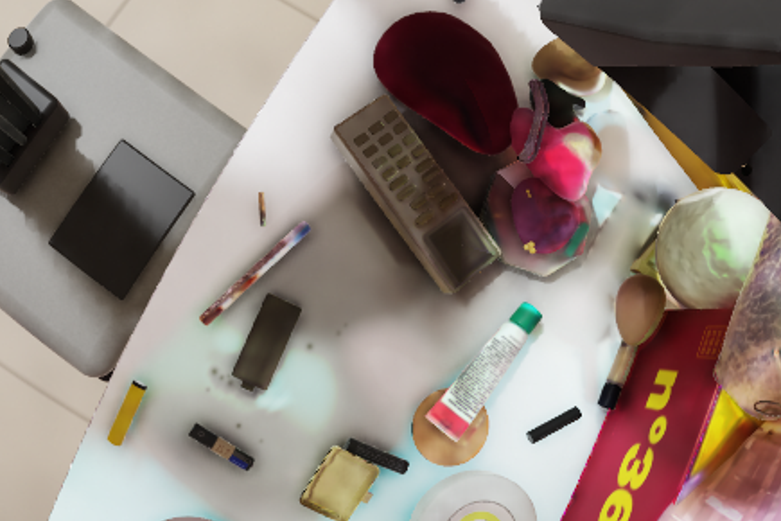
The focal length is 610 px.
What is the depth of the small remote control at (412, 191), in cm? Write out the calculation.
Physical size: about 13.3 cm
Edges: (355, 113), (475, 276)
Size in the image = sqrt((475 - 355)^2 + (276 - 113)^2) = 202 px
Distance = focal length * physical size / size in the image = 610 * 13.3 / 202 = 40.2 cm
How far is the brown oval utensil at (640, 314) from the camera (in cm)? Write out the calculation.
Physical size: about 5.1 cm
Edges: (640, 275), (640, 344)
Size in the image = 344 - 275 = 69 px
Distance = focal length * physical size / size in the image = 610 * 5.1 / 69 = 45.1 cm
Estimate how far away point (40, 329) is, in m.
0.77
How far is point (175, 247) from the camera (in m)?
0.86
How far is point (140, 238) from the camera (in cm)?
83.0
